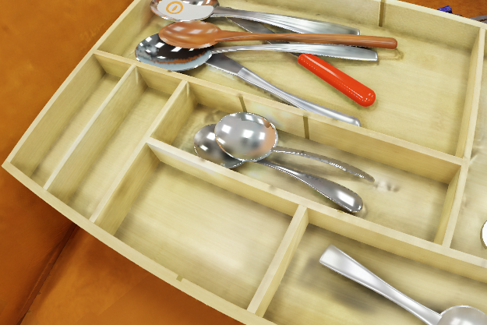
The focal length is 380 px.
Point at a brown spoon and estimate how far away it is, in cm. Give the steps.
Location: (199, 31)
Endpoints: (158, 34), (352, 34)
Apparent size = 352 - 158 = 194 px
Real size ~ 19.0 cm
Distance = focal length * real size / apparent size = 380 * 19.0 / 194 = 37.2 cm
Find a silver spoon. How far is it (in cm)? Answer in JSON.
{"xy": [231, 136], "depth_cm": 30.9}
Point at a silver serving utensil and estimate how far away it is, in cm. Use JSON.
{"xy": [174, 54], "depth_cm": 38.2}
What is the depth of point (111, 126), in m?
0.336
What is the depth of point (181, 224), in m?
0.279
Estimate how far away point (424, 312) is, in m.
0.196
